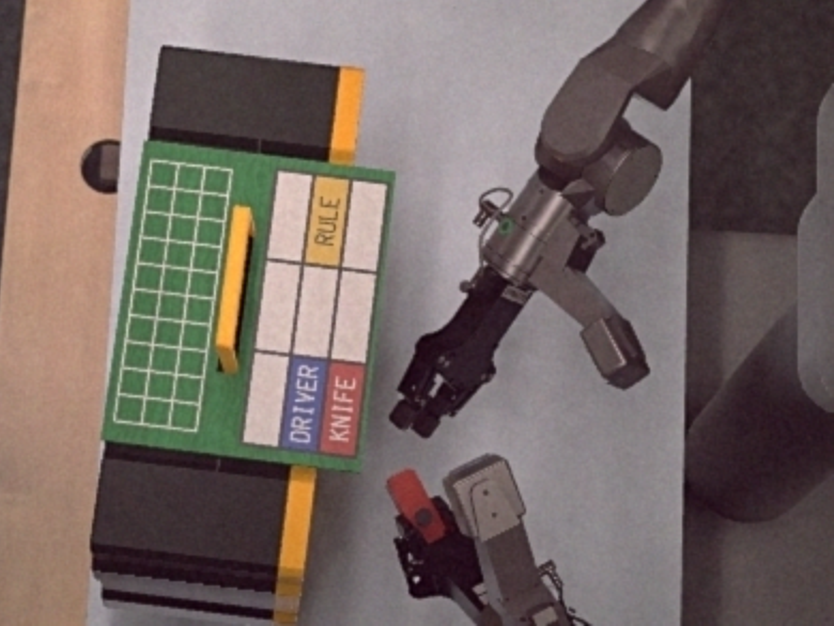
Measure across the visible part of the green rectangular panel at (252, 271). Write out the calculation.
Physical span ≈ 22.9 cm
Edges: (230, 456), (267, 156)
Apparent span = √((267 − 230)² + (456 − 156)²) = 302 px
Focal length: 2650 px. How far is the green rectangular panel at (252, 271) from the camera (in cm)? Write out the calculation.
Depth = focal length × physical span / apparent span = 2650 × 22.9 / 302 = 200.9 cm
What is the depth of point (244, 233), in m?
1.893
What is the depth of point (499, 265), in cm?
210.0
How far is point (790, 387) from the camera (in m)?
2.173
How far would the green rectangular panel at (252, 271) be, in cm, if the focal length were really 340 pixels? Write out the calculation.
Depth = focal length × physical span / apparent span = 340 × 22.9 / 302 = 25.8 cm
